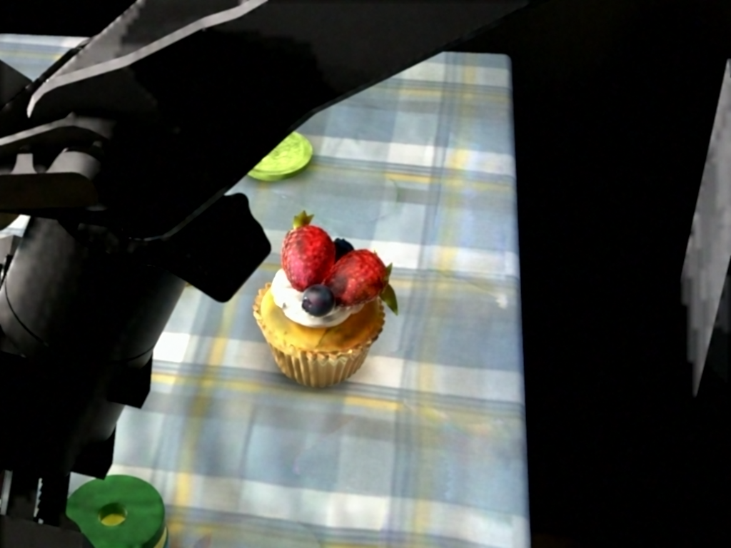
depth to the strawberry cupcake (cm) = 67.2
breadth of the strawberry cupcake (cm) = 5.7
